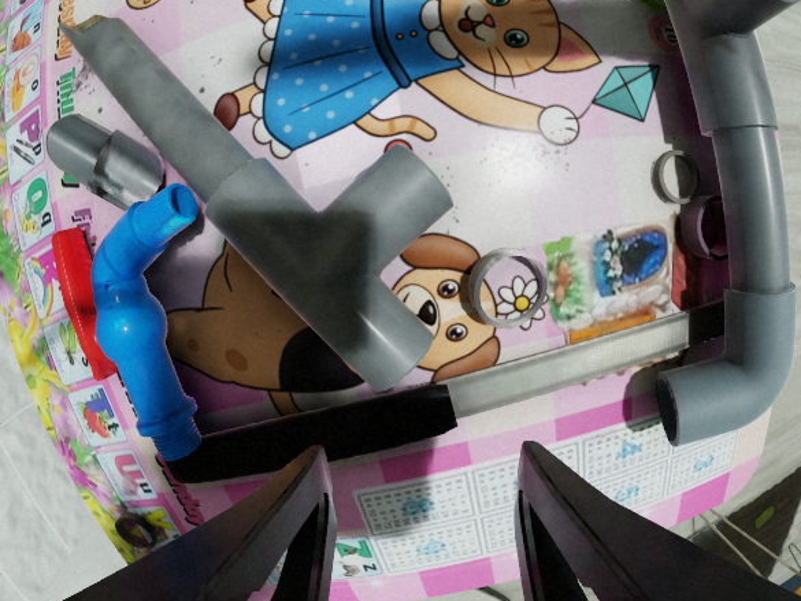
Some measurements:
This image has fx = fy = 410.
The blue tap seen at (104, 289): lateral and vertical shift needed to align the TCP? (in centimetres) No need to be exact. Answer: 11 centimeters left and 4 centimeters up should do it.
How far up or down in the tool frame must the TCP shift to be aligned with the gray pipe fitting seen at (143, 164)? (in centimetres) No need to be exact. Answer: For the arm to point straight at the gray pipe fitting seen at (143, 164), its up/down shift in the end effector's frame is 8 centimeters up.
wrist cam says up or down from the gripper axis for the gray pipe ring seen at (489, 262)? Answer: The gripper should go up.
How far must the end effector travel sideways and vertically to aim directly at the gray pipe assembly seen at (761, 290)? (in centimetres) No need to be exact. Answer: Approximately 12 centimeters right and 4 centimeters up.
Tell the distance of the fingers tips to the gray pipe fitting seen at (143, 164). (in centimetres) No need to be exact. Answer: The gap is 14 centimeters.
